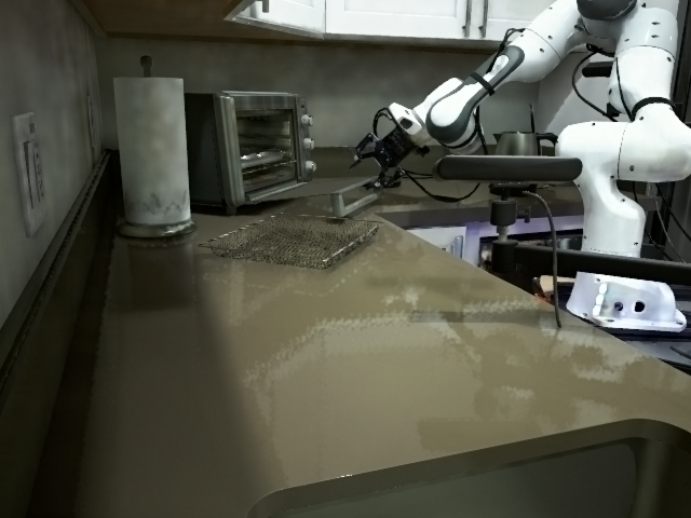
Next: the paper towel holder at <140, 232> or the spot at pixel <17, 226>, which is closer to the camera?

The spot at pixel <17, 226>

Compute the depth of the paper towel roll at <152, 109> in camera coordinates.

Roughly 42.6 inches

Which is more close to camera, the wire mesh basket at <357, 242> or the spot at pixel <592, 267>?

The spot at pixel <592, 267>

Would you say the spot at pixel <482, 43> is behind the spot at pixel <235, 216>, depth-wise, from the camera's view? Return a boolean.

True

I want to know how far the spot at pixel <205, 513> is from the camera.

Roughly 15.5 inches

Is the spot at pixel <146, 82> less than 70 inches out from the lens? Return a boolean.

True

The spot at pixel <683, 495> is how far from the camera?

Roughly 20.4 inches

